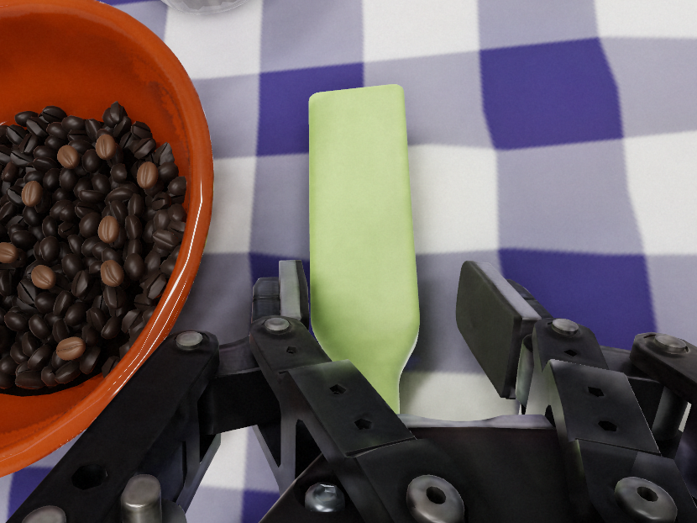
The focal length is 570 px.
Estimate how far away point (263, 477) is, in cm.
18.9
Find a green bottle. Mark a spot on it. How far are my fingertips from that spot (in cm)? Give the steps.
Where the fingertips would meet: at (378, 288), depth ≈ 17.2 cm
Green bottle: at (346, 266), depth ≈ 17.1 cm
Forward = object depth − fingertip depth = 17.1 − 17.2 = -0.1 cm
Right of the fingertips ≈ -1.0 cm
Down from the fingertips ≈ -0.6 cm
Distance = √(forward² + right² + down²) = √((-0.1)² + (-1.0)² + (-0.6)²) = 1.2 cm
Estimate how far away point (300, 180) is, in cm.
21.9
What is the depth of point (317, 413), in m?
0.089
